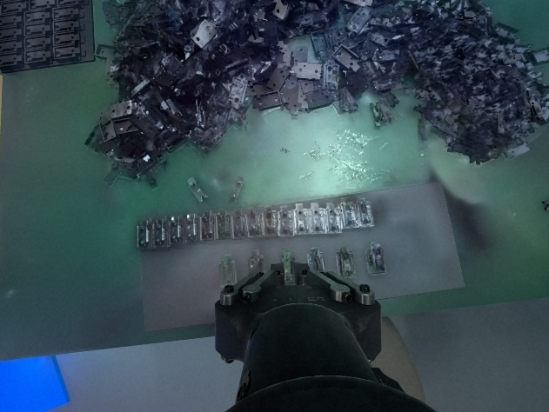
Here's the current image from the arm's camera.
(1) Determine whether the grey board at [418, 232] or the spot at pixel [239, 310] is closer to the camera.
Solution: The spot at pixel [239, 310] is nearer the lens.
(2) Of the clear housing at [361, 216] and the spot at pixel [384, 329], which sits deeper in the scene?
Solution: I think the spot at pixel [384, 329].
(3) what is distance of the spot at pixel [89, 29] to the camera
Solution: 0.270 m from the camera.
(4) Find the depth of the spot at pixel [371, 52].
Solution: It's about 0.261 m away.
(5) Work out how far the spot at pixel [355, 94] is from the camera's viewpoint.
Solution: The camera is 0.249 m from the spot at pixel [355, 94].
